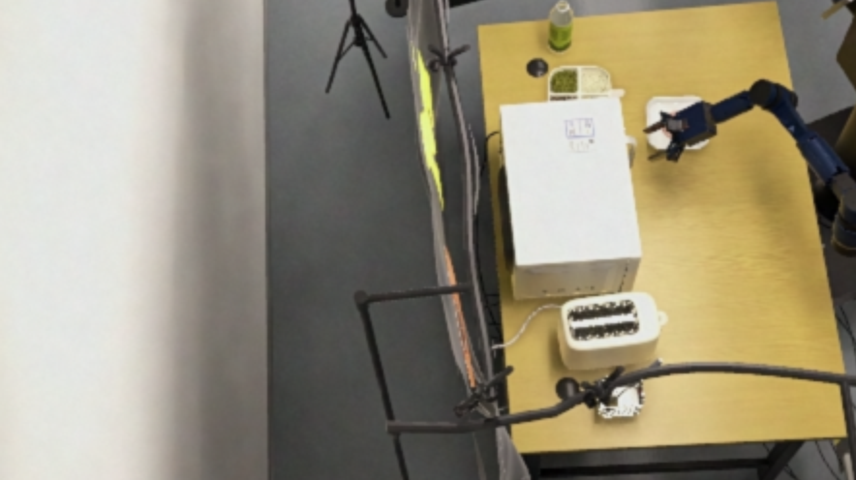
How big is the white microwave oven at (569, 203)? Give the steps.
Real size ≈ 47.6 cm
Opposite edges: (562, 101), (576, 295)
Apparent size = √((576 − 562)² + (295 − 101)²) = 195 px
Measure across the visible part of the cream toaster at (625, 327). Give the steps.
Real size ≈ 25.4 cm
Opposite edges: (557, 336), (665, 323)
Apparent size = √((665 − 557)² + (336 − 323)²) = 109 px
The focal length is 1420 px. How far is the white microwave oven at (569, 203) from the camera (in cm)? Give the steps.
Depth = focal length × real size / apparent size = 1420 × 47.6 / 195 = 346.6 cm
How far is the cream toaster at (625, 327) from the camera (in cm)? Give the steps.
Depth = focal length × real size / apparent size = 1420 × 25.4 / 109 = 330.9 cm
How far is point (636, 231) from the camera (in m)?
3.32
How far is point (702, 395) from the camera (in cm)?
339.8
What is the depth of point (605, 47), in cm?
380.7
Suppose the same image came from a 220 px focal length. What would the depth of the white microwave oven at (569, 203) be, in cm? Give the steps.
Depth = focal length × real size / apparent size = 220 × 47.6 / 195 = 53.7 cm
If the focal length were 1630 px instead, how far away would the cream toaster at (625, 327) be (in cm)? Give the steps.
Depth = focal length × real size / apparent size = 1630 × 25.4 / 109 = 379.8 cm
